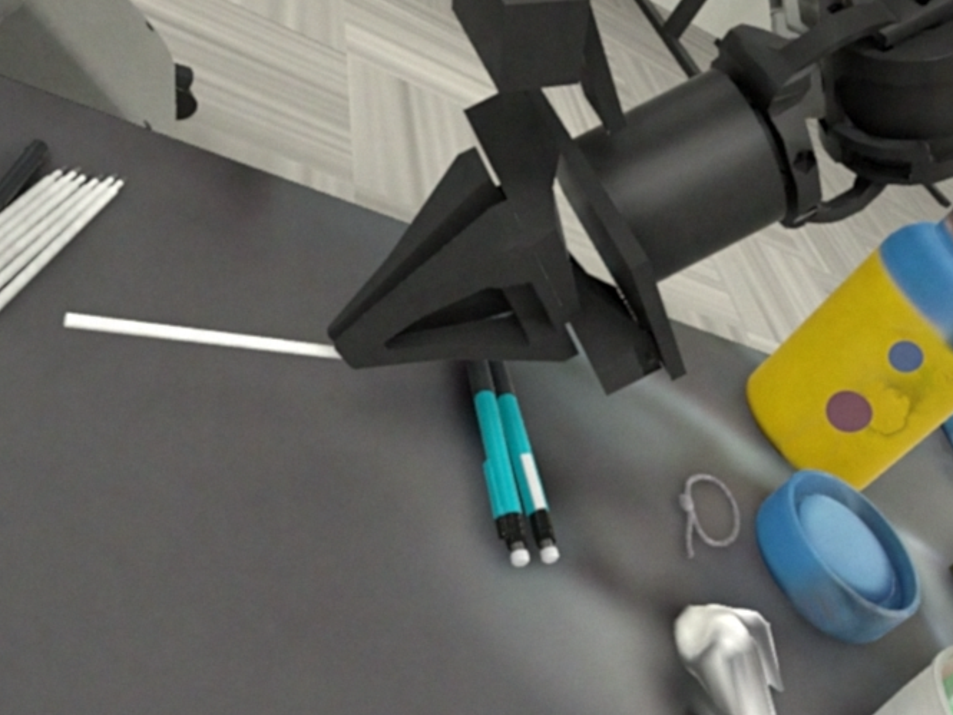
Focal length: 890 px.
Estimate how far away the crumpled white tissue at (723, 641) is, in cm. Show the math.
Physical span ≈ 5.1 cm
Opposite edges: (695, 606), (772, 700)
Apparent span = √((772 − 695)² + (700 − 606)²) = 122 px
Distance = focal length × physical span / apparent span = 890 × 5.1 / 122 = 37.2 cm
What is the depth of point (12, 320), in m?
0.315
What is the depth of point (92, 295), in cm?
34.2
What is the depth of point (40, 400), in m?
0.300
